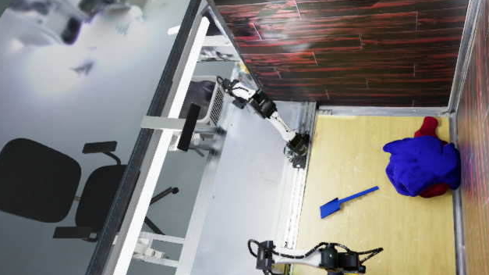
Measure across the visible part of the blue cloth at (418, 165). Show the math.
Physical size ≈ 33.1 cm
Edge pixels: (385, 169), (460, 161)
Size in pixels = √((460 − 385)² + (169 − 161)²) = 75 px
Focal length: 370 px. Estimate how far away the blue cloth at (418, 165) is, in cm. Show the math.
Depth = focal length × physical size / size in pixels = 370 × 33.1 / 75 = 163.3 cm
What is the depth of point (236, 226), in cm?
193.5
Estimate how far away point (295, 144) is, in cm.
193.8
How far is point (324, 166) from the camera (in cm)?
197.0
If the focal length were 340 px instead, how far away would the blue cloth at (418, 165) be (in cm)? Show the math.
Depth = focal length × physical size / size in pixels = 340 × 33.1 / 75 = 150.1 cm
